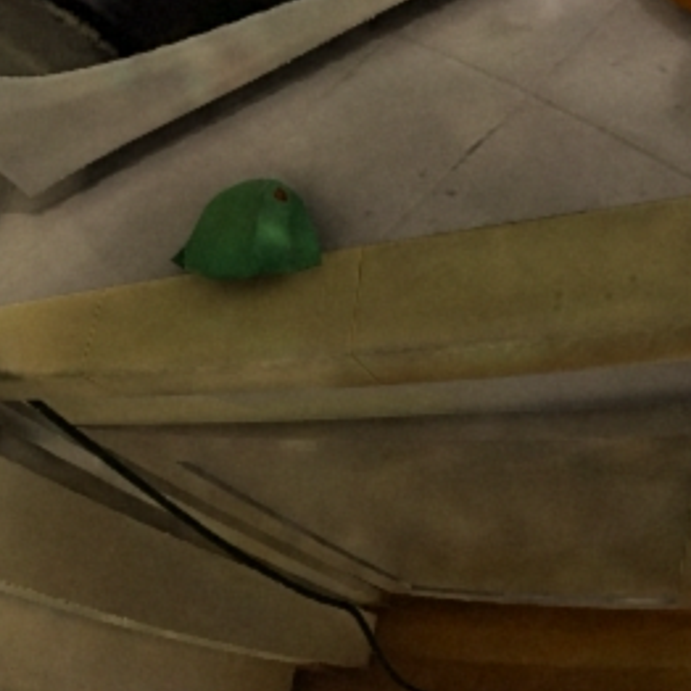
**Which of the two, the spot at pixel [360, 555] or the cabinet door at pixel [515, 497], is further from the camera? Answer in a sentence.**
Of the spot at pixel [360, 555] and the cabinet door at pixel [515, 497], the one sitting further away is the spot at pixel [360, 555].

**Is it the case that the spot at pixel [312, 138] is closer to the camera than the spot at pixel [133, 610]? True or false?**
True

**Find the distance between the spot at pixel [54, 304] and the camera. Answer in a sentence.**
Looking through the camera, the spot at pixel [54, 304] is about 39.9 cm away.

**How far from the camera would you say the spot at pixel [407, 270] is? Answer in a sentence.**
The spot at pixel [407, 270] is at a depth of 29.9 cm.

**is the spot at pixel [172, 652] further away than 200 cm from cam
True or false?**
False

**What is the distance between the spot at pixel [54, 304] and the cabinet door at pixel [515, 497], measured point to point? Answer in a sentence.**
The vector from the spot at pixel [54, 304] to the cabinet door at pixel [515, 497] has a length of 33.8 cm.

